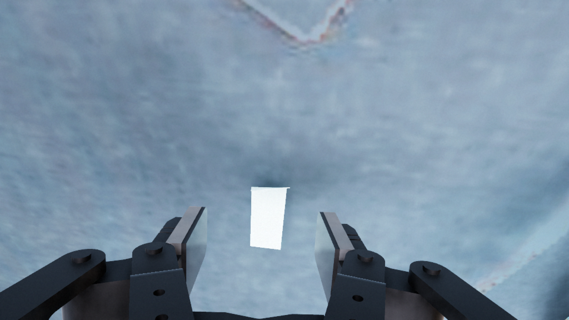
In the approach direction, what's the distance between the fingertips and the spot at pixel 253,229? 5.5 centimetres.
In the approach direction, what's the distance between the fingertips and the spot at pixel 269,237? 5.6 centimetres.
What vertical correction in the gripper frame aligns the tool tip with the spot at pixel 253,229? Down: 2.2 centimetres.
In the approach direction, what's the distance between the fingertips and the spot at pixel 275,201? 4.5 centimetres.
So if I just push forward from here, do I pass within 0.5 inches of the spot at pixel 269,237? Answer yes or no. No.
